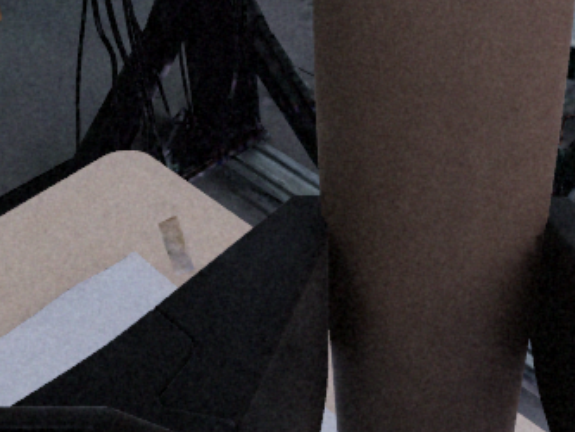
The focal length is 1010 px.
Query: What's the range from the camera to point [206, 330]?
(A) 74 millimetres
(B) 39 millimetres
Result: (A) 74 millimetres
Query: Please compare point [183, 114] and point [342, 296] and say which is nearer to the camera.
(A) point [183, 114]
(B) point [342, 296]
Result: (B) point [342, 296]
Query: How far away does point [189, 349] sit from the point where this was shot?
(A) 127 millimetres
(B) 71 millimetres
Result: (B) 71 millimetres
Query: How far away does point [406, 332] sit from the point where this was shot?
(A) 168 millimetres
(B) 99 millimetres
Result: (B) 99 millimetres
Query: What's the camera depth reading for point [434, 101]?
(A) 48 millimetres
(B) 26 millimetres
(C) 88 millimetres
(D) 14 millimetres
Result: (C) 88 millimetres
